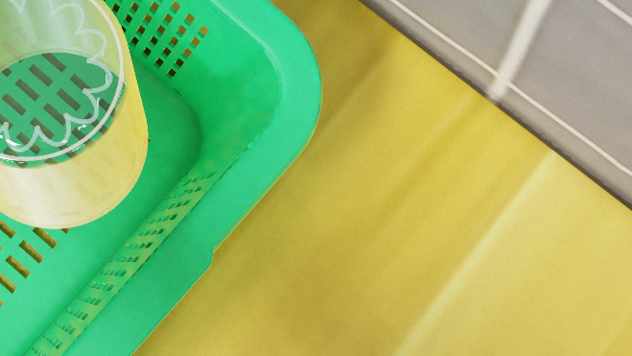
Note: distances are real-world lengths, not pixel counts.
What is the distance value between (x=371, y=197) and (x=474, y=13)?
0.126 metres

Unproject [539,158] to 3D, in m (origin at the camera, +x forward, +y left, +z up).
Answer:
(0.911, -0.094, 0.008)

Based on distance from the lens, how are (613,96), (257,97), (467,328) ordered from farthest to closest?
(467,328) > (257,97) > (613,96)

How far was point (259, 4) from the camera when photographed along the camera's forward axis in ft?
2.671

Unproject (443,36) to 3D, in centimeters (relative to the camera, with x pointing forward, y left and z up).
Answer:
(86.3, -5.1, 5.6)

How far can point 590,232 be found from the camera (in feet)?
2.975

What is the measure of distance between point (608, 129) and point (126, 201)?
0.674 ft

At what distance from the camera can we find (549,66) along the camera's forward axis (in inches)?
31.45

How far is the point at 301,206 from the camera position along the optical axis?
903 mm

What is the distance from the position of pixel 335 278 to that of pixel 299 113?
11.3 centimetres

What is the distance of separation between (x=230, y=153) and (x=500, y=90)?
0.406ft

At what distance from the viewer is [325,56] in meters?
0.915

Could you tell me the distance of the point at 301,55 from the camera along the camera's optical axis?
31.95 inches

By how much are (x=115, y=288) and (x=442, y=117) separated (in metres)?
0.178

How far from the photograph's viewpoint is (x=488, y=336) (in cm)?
89.7

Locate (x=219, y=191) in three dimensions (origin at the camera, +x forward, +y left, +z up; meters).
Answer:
(0.801, 0.036, -0.005)

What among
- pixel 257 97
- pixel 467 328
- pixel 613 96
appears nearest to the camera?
pixel 613 96

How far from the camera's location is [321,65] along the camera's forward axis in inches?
35.98

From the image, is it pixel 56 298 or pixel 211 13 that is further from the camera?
pixel 56 298

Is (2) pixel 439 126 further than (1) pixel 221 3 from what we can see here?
Yes

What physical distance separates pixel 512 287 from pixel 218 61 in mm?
160

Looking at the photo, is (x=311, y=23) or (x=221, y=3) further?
(x=311, y=23)

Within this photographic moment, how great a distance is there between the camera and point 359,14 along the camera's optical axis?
3.013 feet
